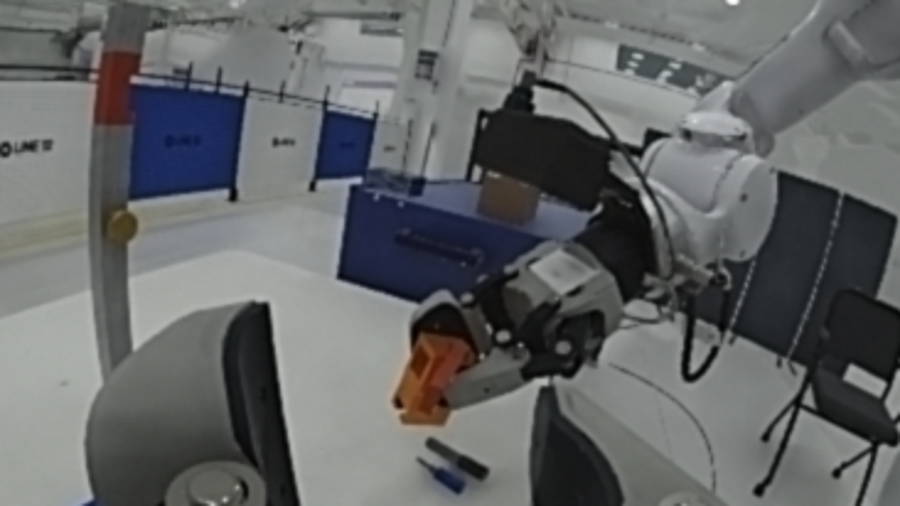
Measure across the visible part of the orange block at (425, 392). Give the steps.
Actual size ≈ 5.9 cm
Edges: (410, 424), (454, 336)
Size in pixels = √((454 - 410)² + (424 - 336)²) = 98 px
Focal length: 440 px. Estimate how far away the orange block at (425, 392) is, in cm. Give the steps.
Depth = focal length × actual size / size in pixels = 440 × 5.9 / 98 = 26.5 cm
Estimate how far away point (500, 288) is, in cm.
26.6
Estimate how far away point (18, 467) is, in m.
0.216
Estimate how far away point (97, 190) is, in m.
0.149
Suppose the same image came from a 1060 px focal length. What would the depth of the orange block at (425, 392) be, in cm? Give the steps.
Depth = focal length × actual size / size in pixels = 1060 × 5.9 / 98 = 63.8 cm
